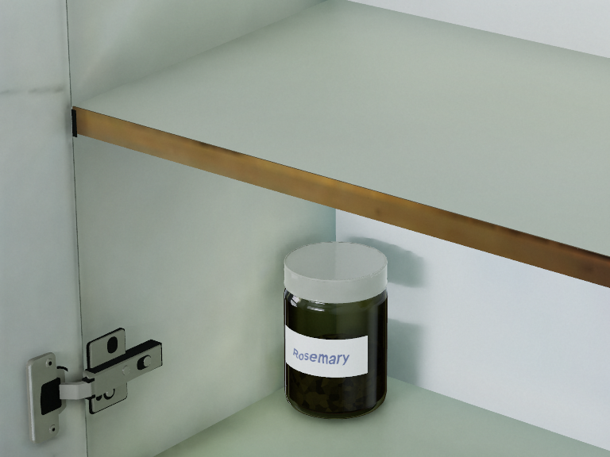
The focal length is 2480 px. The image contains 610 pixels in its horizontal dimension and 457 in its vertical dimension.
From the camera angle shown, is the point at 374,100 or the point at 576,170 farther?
the point at 374,100

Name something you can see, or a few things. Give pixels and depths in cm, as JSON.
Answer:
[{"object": "rosemary jar", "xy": [339, 359], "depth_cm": 181.1}]

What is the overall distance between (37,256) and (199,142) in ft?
0.514

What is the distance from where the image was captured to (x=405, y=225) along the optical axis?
1.469 meters

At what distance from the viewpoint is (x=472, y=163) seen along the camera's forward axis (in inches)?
59.55

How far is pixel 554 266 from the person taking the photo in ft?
4.602

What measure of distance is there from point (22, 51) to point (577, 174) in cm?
36.9

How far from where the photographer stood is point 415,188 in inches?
58.24

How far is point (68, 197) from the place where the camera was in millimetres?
1652

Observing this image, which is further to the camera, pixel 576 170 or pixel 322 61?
pixel 322 61

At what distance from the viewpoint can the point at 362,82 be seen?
5.438 feet

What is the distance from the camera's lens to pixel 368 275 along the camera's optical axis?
5.896 feet

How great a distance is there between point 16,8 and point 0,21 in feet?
0.046

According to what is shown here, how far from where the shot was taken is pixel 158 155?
5.222 feet

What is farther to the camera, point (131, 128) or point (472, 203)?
point (131, 128)

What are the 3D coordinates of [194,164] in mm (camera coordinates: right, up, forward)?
(-70, 41, 1572)

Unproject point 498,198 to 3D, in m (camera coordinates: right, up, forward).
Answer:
(0.114, 0.018, 1.460)

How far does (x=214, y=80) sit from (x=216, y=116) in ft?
0.231
